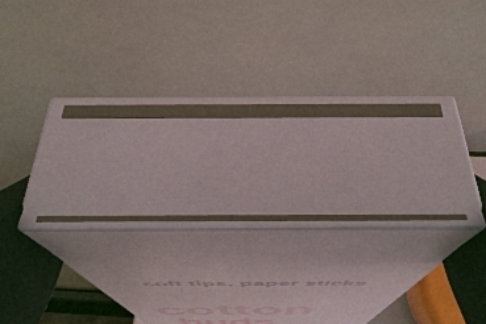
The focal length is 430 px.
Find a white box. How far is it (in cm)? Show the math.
Position in the image: (370, 204)
Endpoints: (21, 215), (481, 213)
Size in the image = √((481 - 21)² + (215 - 213)²) = 460 px
Physical size ≈ 6.9 cm
Distance from the camera = focal length × physical size / size in the image = 430 × 6.9 / 460 = 6.5 cm
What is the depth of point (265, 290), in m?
0.097
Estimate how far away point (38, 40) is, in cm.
16.2
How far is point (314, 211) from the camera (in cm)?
6.5
